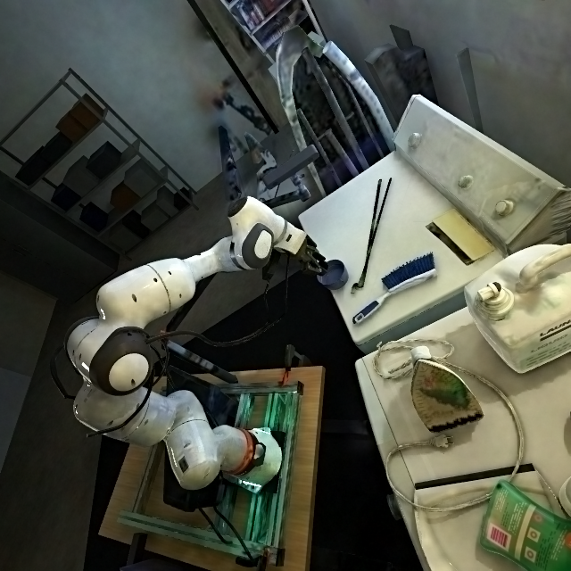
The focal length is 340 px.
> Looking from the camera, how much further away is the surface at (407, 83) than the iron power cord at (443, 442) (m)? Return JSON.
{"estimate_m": 1.037}
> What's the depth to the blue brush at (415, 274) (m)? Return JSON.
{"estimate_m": 1.057}
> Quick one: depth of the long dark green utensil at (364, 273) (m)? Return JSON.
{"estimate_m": 1.181}
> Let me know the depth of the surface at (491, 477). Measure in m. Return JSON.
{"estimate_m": 0.661}
